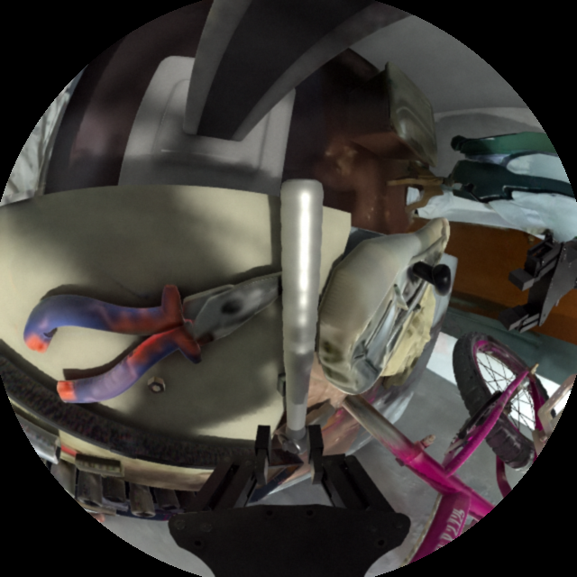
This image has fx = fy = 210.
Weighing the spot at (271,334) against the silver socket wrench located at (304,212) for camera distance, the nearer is the silver socket wrench located at (304,212).
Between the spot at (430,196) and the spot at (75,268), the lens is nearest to the spot at (75,268).
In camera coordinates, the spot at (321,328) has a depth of 137 millimeters.
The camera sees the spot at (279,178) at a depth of 580 millimeters.
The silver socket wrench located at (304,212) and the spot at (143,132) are 609 millimeters apart.
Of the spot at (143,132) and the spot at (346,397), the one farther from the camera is the spot at (143,132).
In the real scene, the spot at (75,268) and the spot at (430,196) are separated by 1694 millimeters, point to point.
